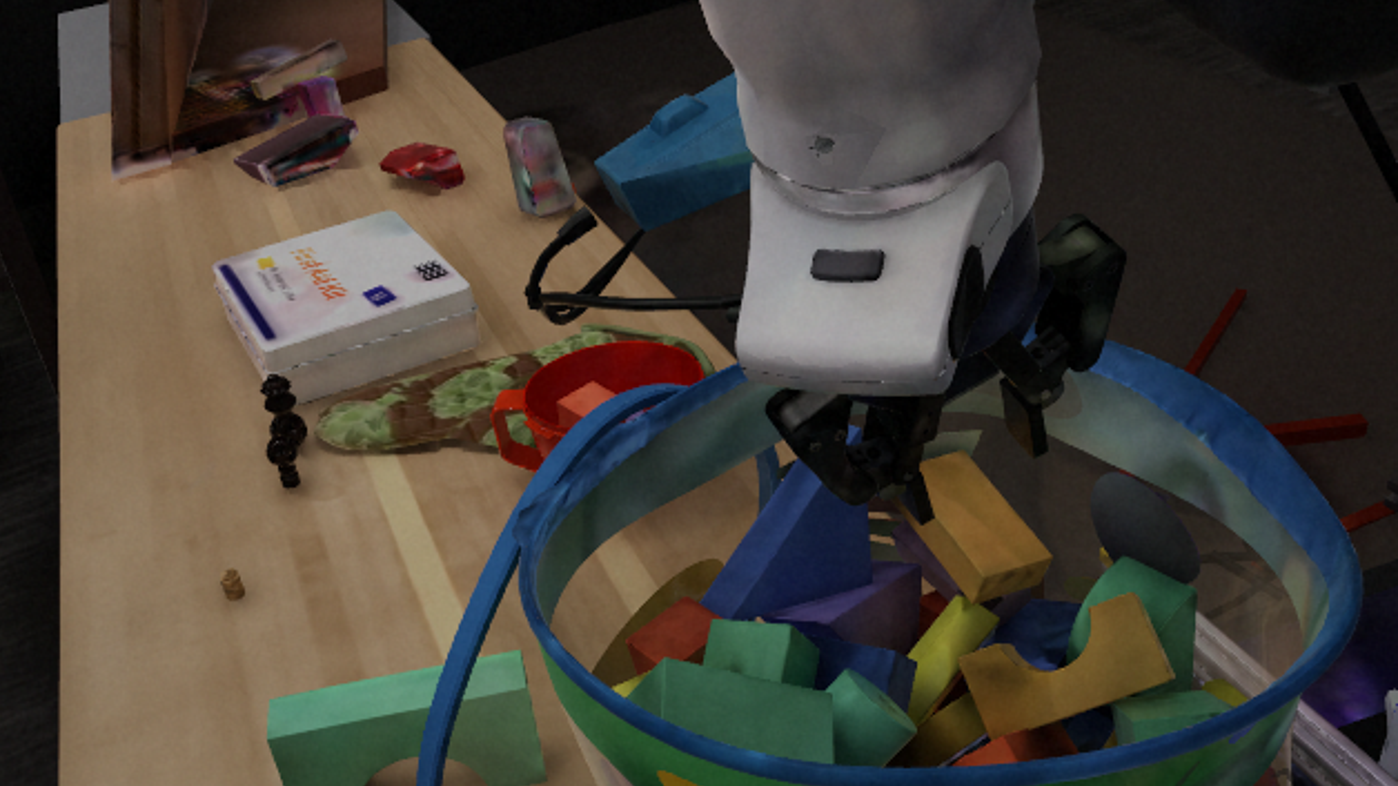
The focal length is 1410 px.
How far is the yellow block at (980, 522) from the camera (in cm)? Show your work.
Real size ≈ 4.3 cm
Edges: (937, 557), (1008, 501)
Size in the image = √((1008 - 937)² + (557 - 501)²) = 90 px
Depth = focal length × real size / size in the image = 1410 × 4.3 / 90 = 67.4 cm
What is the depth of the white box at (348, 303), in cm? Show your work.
Real size ≈ 21.2 cm
Edges: (240, 339), (454, 269)
Size in the image = √((454 - 240)² + (339 - 269)²) = 225 px
Depth = focal length × real size / size in the image = 1410 × 21.2 / 225 = 132.9 cm
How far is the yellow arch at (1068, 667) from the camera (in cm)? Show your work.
Real size ≈ 7.6 cm
Edges: (975, 703), (1155, 634)
Size in the image = √((1155 - 975)² + (703 - 634)²) = 193 px
Depth = focal length × real size / size in the image = 1410 × 7.6 / 193 = 55.5 cm
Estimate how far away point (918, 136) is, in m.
0.388
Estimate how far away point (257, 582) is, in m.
1.058
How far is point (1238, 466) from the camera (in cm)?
54.2
